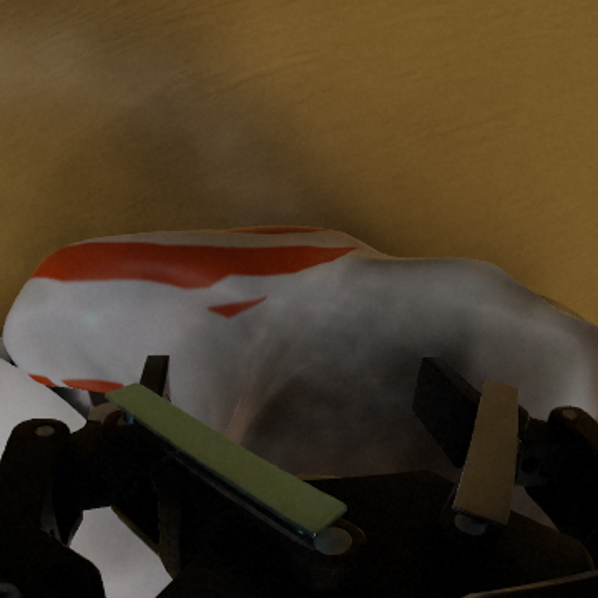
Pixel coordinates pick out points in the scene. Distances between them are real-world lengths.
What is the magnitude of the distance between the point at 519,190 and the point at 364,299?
0.211 m

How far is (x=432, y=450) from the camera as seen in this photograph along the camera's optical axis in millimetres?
174

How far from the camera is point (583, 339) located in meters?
0.167

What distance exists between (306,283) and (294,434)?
6.1 cm

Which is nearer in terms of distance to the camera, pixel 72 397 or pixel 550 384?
pixel 550 384

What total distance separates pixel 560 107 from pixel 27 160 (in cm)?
37.9

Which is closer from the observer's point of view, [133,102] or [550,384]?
[550,384]

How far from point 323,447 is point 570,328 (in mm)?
108

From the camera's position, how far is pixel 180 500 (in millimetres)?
84

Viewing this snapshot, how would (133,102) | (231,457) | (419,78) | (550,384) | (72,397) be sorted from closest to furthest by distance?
(231,457) → (550,384) → (72,397) → (133,102) → (419,78)

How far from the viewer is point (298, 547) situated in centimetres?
6.8

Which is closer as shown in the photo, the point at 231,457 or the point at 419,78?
the point at 231,457

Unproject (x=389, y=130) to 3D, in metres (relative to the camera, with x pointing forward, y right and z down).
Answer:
(0.295, 0.060, -0.106)

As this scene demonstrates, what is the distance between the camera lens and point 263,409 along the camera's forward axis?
18.6 centimetres

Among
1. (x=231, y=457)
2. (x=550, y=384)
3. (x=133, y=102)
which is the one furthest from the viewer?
(x=133, y=102)

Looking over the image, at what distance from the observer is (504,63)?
30.3 centimetres

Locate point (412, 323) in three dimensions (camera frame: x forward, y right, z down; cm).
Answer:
(18.0, 4.3, 0.9)

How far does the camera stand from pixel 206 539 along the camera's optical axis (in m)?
0.094

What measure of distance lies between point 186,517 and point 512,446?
68 millimetres

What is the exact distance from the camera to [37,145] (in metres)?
0.251

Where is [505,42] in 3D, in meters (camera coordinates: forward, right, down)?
(0.300, 0.158, -0.183)

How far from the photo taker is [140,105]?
260 millimetres

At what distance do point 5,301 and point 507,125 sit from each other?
1.182 ft
